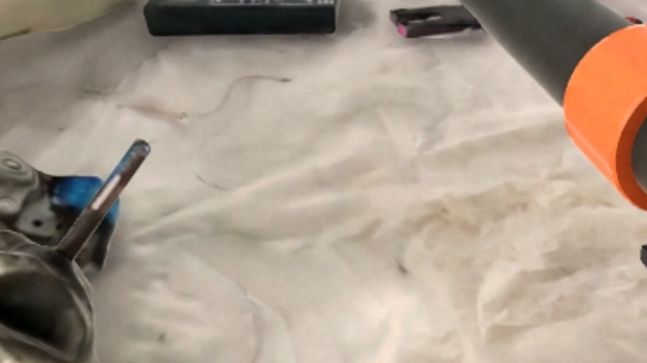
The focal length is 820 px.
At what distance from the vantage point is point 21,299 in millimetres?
357

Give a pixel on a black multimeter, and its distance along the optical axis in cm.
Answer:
(263,11), 58.4 cm

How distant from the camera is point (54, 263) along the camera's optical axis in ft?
1.185

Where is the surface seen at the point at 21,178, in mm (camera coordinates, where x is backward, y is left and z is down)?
(-410, 147, -1)

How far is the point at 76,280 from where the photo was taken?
0.366 metres

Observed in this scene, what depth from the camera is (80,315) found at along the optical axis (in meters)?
0.362

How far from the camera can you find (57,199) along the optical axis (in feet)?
1.386

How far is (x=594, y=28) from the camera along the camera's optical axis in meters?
0.324

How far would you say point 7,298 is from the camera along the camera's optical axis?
35.5 centimetres

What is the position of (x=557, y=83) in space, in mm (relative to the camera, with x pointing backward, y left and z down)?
(-332, -96, -40)

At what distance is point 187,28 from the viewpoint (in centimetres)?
59.5
